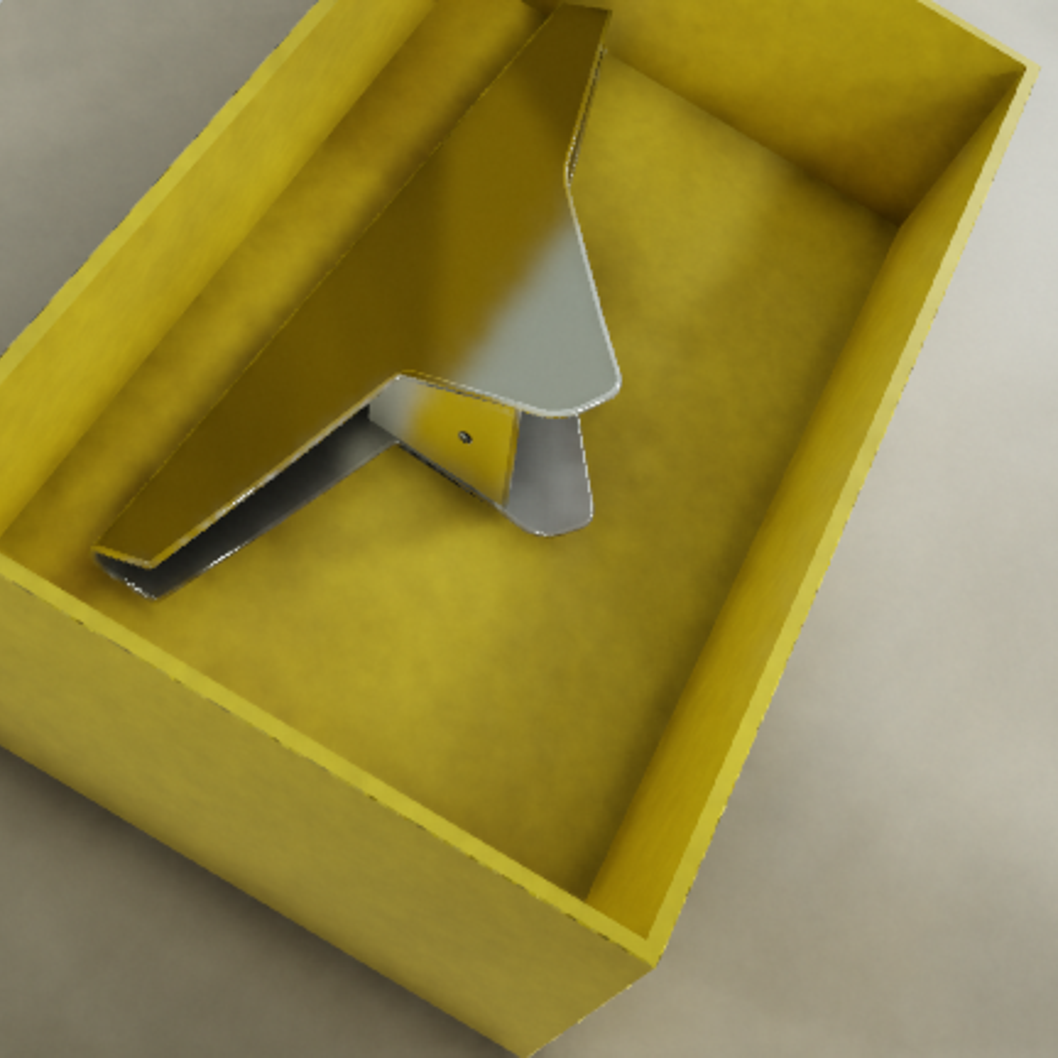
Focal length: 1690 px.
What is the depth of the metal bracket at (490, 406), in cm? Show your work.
Actual size ~ 7.0 cm
Opposite edges: (332, 269), (592, 494)
Size in pixels = sqrt((592 - 332)**2 + (494 - 269)**2) = 344 px
Depth = focal length * actual size / size in pixels = 1690 * 7.0 / 344 = 34.4 cm
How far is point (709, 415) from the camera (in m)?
0.366
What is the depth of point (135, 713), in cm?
25.4
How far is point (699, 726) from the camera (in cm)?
29.5
